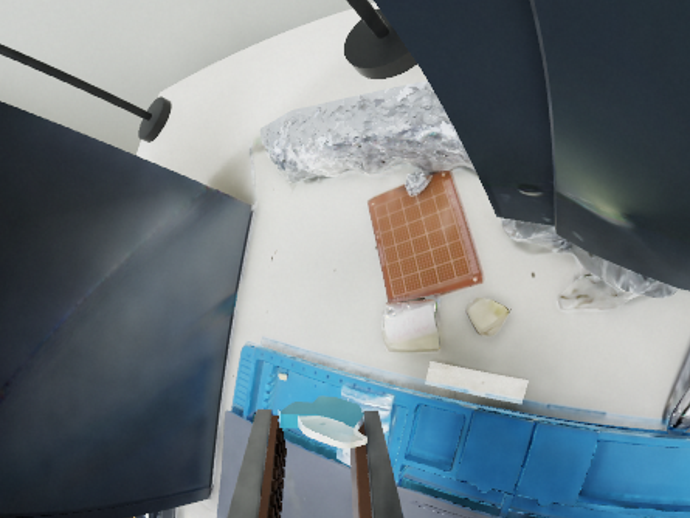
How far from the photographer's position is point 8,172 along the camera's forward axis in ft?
0.53

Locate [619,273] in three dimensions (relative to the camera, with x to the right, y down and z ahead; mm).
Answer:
(145, 7, 153)

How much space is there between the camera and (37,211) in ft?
0.61

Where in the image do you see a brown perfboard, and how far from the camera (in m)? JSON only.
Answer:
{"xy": [410, 255], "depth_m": 0.260}

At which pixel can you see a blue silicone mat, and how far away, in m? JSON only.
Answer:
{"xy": [656, 480], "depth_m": 0.132}

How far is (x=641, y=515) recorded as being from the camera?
5.11 inches

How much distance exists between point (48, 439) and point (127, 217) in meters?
0.19

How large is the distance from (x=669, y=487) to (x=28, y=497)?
1.472 feet

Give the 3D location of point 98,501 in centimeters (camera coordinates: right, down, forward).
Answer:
(-21.0, 20.9, 20.8)

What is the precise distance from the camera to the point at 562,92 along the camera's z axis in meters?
0.07

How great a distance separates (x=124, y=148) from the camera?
1.08m

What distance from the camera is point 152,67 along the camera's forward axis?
572mm

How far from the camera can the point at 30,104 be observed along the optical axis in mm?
728

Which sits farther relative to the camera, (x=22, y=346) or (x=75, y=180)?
(x=75, y=180)

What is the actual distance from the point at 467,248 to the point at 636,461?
0.606 feet

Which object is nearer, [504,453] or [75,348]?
[504,453]

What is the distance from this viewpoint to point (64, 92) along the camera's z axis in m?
0.67

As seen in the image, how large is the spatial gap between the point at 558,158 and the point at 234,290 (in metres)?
0.31

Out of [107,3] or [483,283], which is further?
[107,3]
